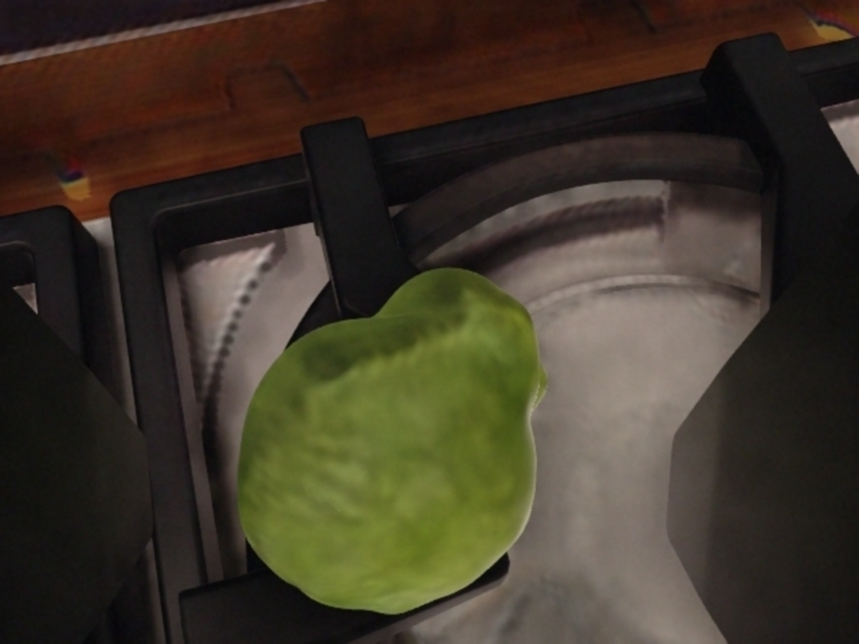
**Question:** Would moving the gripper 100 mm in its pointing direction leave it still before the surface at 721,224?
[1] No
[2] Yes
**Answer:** 1

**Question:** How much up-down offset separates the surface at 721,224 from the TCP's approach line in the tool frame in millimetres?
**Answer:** up by 19 mm

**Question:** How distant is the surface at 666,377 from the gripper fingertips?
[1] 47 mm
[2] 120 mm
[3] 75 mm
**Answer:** 1

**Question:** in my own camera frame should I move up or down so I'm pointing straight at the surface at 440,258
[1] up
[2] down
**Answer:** 1

